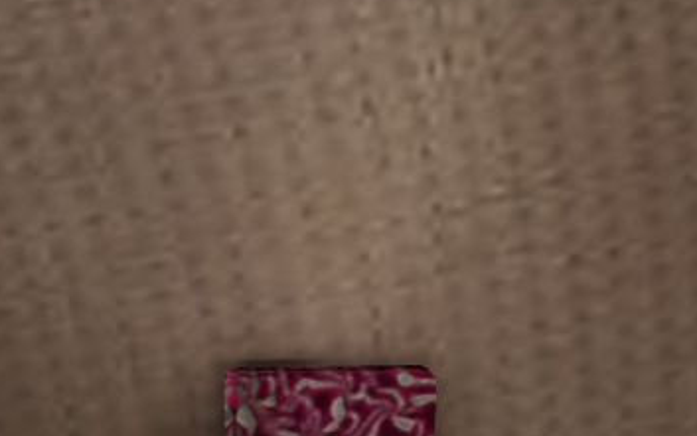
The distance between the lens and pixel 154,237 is 97 millimeters.
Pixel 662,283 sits 121 millimeters from the camera.
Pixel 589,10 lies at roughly 116 millimeters from the camera.
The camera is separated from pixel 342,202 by 106 millimeters.
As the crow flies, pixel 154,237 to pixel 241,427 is 58 millimeters.
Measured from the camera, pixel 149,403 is 97 millimeters away.
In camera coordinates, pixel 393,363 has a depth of 108 millimeters.
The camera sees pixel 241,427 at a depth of 95 millimeters.
